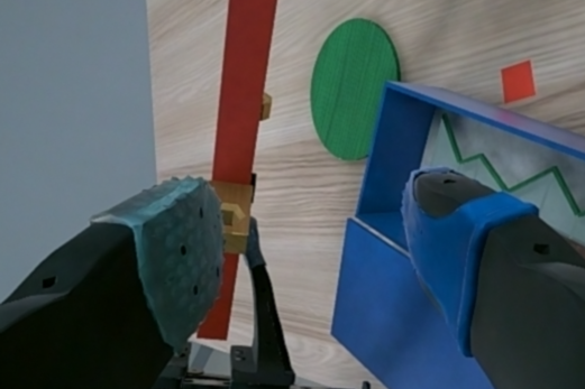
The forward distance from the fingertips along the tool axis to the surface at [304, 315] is 245 millimetres.
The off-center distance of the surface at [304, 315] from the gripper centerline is 25 millimetres to the left.
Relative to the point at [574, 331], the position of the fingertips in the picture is higher.
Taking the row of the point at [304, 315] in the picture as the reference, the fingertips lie above it.
